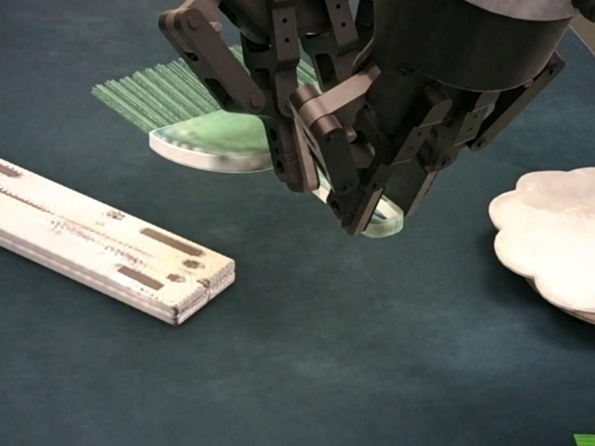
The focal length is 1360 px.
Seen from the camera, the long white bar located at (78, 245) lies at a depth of 32.1 inches.
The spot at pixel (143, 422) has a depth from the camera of 28.0 inches.
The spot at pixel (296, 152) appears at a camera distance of 25.6 inches.
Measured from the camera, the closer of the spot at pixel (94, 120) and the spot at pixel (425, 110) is the spot at pixel (425, 110).
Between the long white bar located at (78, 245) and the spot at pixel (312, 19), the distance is 9.7 inches.
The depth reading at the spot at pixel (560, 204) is 33.6 inches.
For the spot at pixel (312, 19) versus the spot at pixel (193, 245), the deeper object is the spot at pixel (193, 245).
